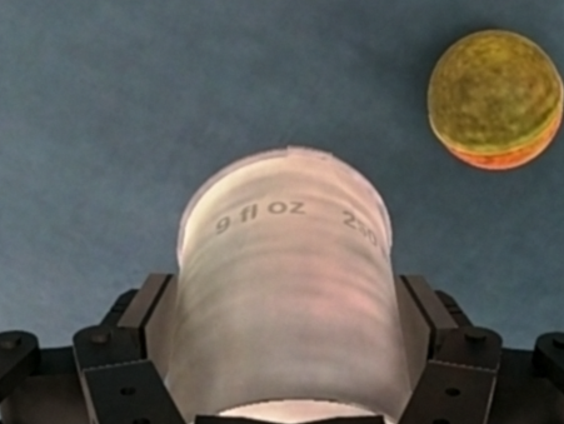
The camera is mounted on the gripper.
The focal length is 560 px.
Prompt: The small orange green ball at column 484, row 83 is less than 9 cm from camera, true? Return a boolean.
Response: false

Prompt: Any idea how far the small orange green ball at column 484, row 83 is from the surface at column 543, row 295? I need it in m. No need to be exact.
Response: 0.16 m

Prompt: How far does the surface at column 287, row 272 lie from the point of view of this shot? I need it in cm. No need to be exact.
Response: 12 cm

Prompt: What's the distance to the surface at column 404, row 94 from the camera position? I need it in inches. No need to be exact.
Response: 9 in

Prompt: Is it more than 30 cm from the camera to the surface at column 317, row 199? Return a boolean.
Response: false

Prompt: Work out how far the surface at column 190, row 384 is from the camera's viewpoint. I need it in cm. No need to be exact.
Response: 11 cm

